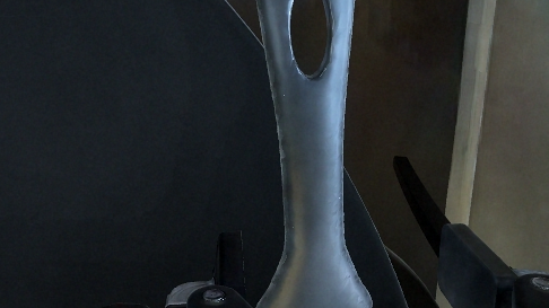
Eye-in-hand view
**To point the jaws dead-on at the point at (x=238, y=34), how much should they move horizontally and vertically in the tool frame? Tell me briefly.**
Just 3.0 cm left and 6.0 cm up.

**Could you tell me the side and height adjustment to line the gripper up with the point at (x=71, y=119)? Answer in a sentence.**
The offset is 11.2 cm left and 2.0 cm up.

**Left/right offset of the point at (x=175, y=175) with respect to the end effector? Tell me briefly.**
6.3 cm left, roughly.

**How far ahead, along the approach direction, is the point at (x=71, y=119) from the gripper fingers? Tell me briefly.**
11.1 cm more.

